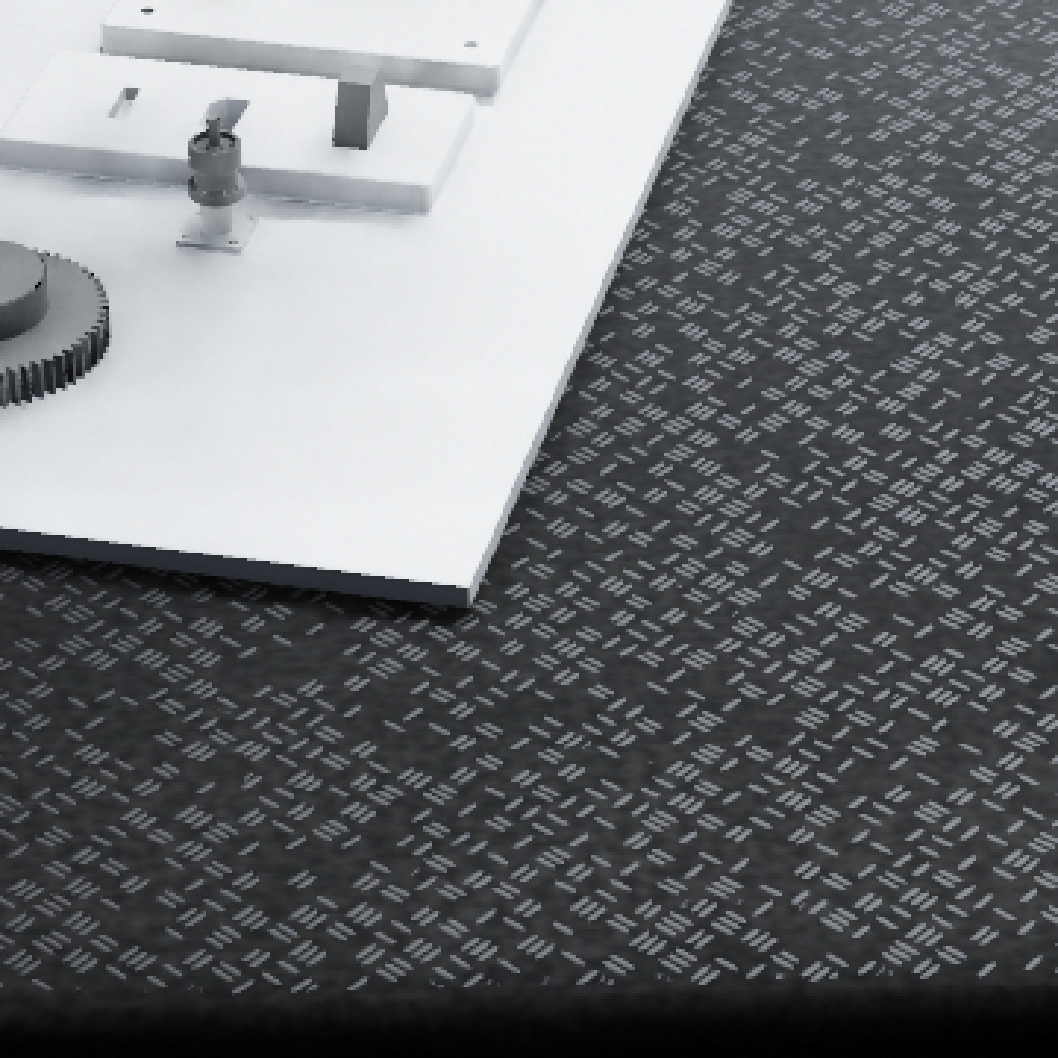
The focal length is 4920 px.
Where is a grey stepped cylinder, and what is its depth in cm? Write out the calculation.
Position in the image: (227, 189)
Endpoints: (217, 115), (217, 208)
Apparent size = 208 - 115 = 93 px
Physical size ≈ 2.4 cm
Depth = focal length * physical size / apparent size = 4920 * 2.4 / 93 = 127.0 cm
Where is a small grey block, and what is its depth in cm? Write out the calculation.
Position in the image: (365, 121)
Endpoints: (357, 149), (365, 64)
Apparent size = sqrt((365 - 357)^2 + (149 - 64)^2) = 85 px
Physical size ≈ 2.2 cm
Depth = focal length * physical size / apparent size = 4920 * 2.2 / 85 = 127.3 cm
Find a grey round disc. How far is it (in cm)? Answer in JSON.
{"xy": [48, 298], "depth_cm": 121.0}
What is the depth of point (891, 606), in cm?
112.5
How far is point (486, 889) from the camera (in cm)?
103.9
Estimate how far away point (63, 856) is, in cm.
105.0
